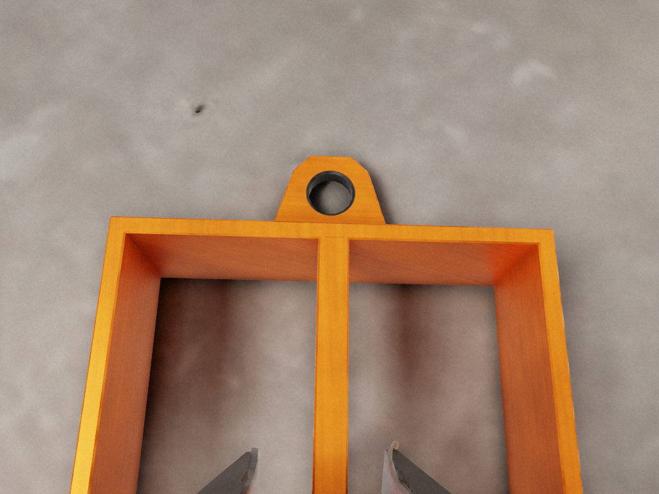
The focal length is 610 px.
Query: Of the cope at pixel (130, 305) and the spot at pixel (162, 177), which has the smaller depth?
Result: It's the cope at pixel (130, 305).
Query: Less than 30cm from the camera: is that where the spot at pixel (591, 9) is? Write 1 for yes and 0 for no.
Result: 1
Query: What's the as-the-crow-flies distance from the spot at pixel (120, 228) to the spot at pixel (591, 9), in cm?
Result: I'd say 17.2cm.
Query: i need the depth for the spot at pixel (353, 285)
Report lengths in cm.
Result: I'd estimate 17.2cm.
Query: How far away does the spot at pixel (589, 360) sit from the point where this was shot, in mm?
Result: 168mm.
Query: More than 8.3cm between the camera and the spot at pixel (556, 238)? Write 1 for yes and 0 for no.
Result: 1
